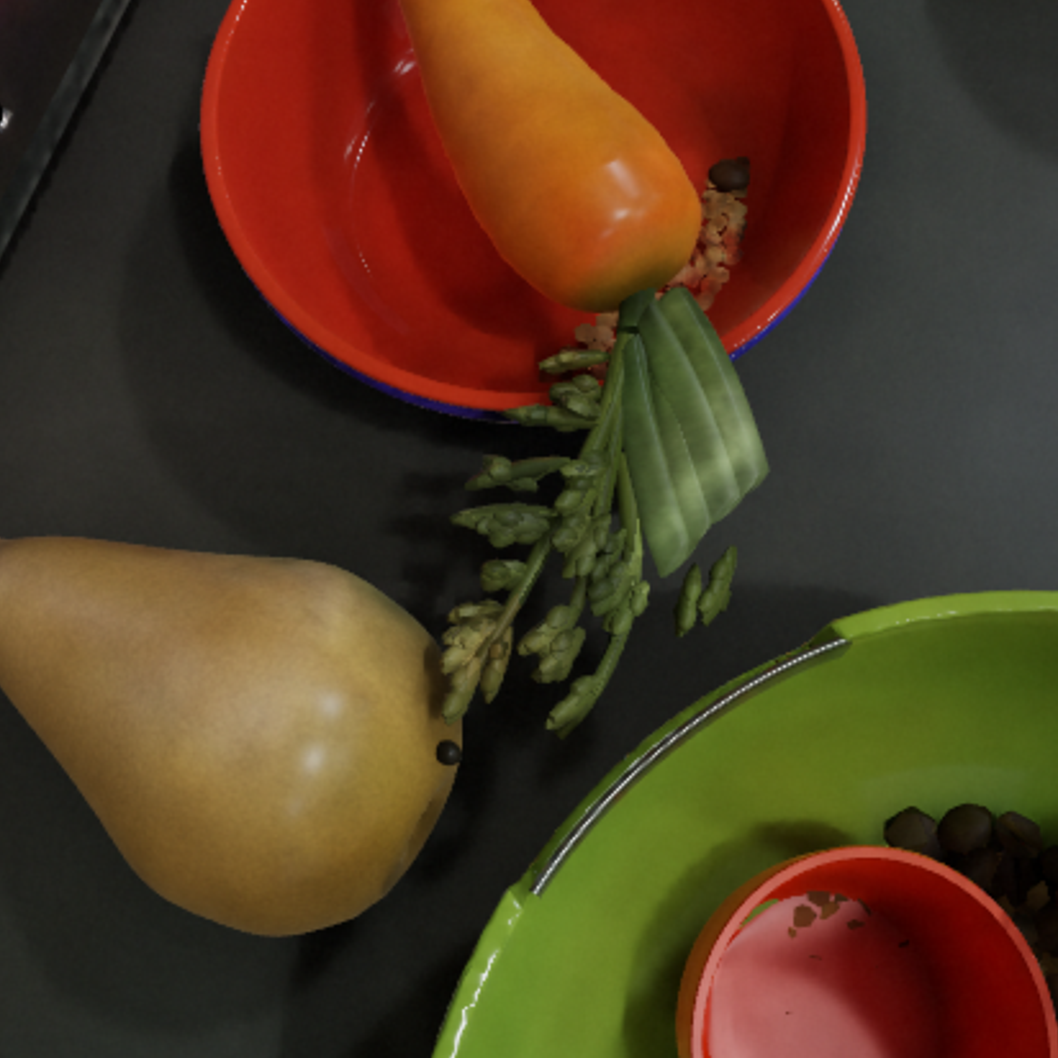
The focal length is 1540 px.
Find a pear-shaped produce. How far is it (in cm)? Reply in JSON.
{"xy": [134, 681], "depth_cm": 27.0}
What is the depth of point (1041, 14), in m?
0.396
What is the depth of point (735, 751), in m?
0.275
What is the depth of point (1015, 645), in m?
0.265
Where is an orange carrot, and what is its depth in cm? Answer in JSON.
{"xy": [622, 183], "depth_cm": 28.7}
